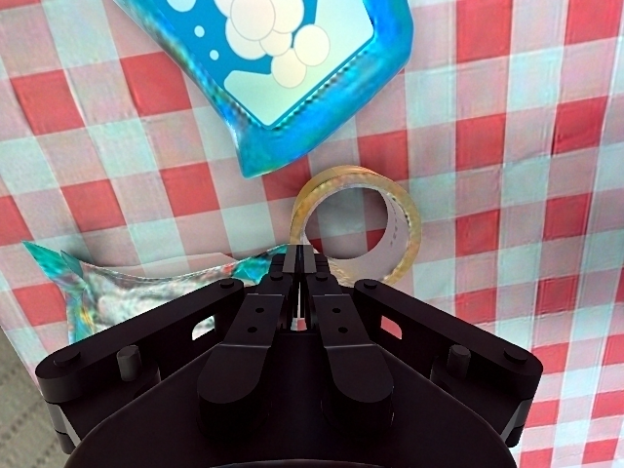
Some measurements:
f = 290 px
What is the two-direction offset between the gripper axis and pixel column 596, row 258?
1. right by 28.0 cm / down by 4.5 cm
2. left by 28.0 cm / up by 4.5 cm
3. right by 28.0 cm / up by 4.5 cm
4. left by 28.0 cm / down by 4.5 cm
1.
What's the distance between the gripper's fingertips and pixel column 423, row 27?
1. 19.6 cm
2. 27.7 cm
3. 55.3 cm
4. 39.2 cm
1.
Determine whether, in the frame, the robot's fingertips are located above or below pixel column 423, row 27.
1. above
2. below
2.
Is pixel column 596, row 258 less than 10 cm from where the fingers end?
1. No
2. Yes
1.
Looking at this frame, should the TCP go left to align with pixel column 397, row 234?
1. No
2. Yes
1.
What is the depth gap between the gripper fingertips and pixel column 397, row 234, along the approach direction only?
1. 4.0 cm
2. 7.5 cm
2.
